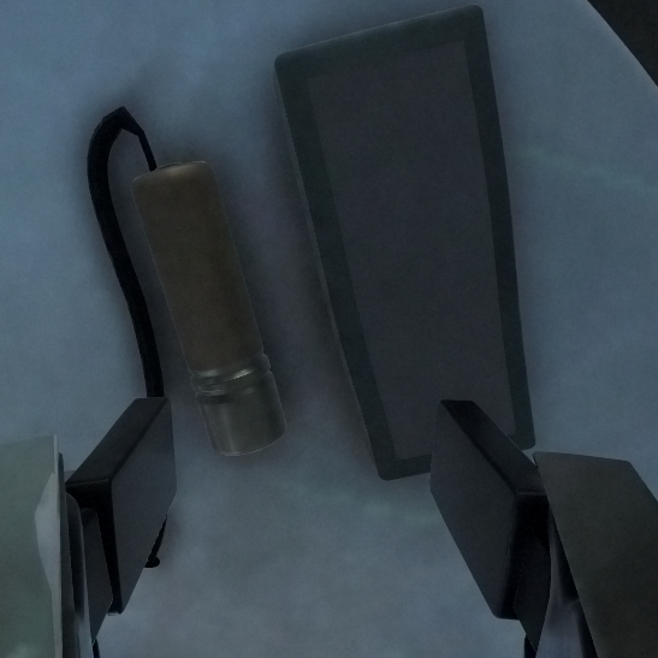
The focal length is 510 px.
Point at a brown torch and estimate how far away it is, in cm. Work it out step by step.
Pixel: (199, 273)
Endpoints: (167, 164), (256, 451)
Size in pixels = sqrt((256 - 167)^2 + (451 - 164)^2) = 300 px
Actual size ≈ 8.8 cm
Distance = focal length * actual size / size in pixels = 510 * 8.8 / 300 = 15.0 cm
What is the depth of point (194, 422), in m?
0.190
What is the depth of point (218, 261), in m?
0.149
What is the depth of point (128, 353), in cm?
18.1
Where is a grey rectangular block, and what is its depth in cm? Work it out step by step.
Pixel: (403, 274)
Endpoints: (317, 269), (512, 223)
Size in pixels = sqrt((512 - 317)^2 + (269 - 223)^2) = 200 px
Actual size ≈ 5.4 cm
Distance = focal length * actual size / size in pixels = 510 * 5.4 / 200 = 13.8 cm
